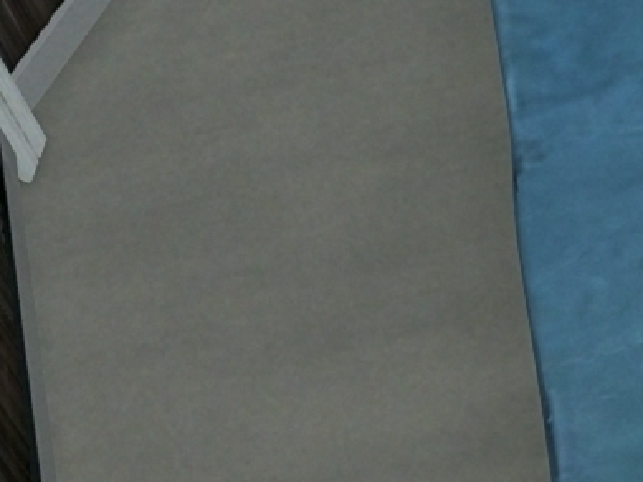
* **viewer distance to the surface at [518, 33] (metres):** 1.32
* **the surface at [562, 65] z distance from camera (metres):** 1.30
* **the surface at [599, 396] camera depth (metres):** 1.20
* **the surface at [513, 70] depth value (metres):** 1.31
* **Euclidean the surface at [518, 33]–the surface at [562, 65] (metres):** 0.03
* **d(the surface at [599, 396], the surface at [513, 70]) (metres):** 0.19
